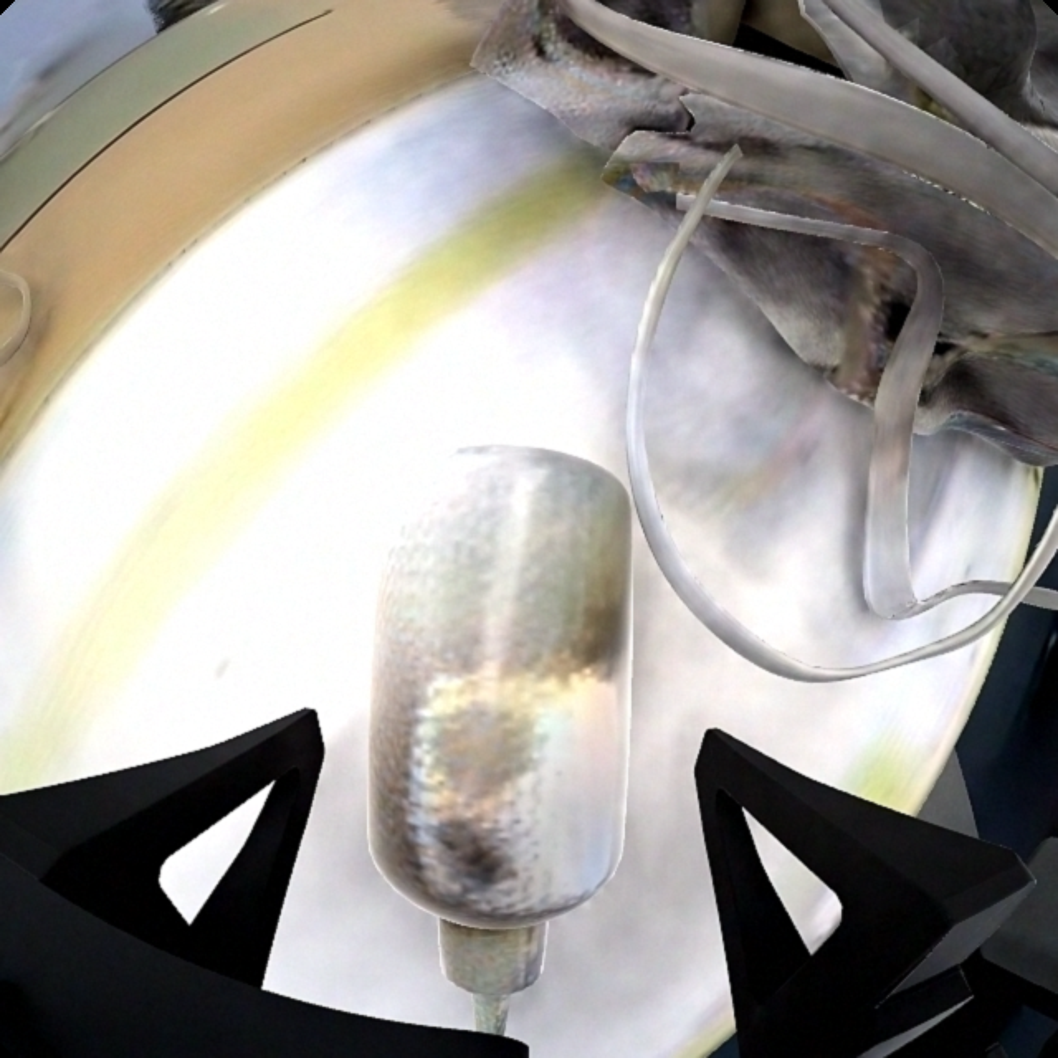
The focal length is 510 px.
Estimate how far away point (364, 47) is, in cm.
24.7
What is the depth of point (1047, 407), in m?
0.11
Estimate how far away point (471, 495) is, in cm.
9.6
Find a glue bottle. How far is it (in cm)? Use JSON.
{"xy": [521, 791], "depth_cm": 8.2}
